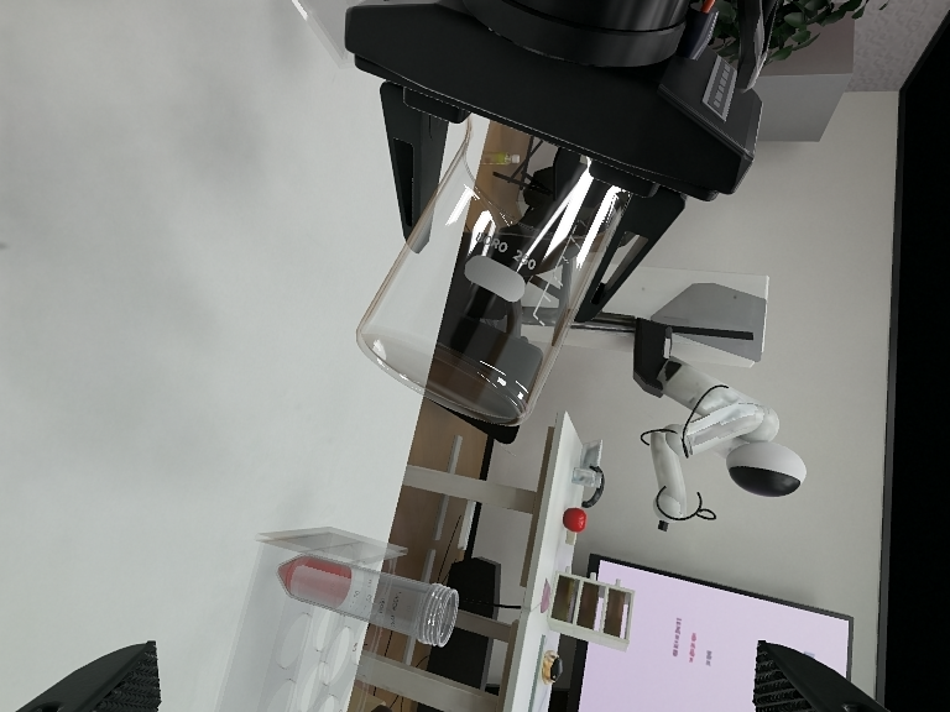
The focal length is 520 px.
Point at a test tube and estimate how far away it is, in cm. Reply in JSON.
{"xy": [411, 598], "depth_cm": 28.9}
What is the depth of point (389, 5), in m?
0.141
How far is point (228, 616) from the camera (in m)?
0.300
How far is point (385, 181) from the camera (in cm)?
40.2
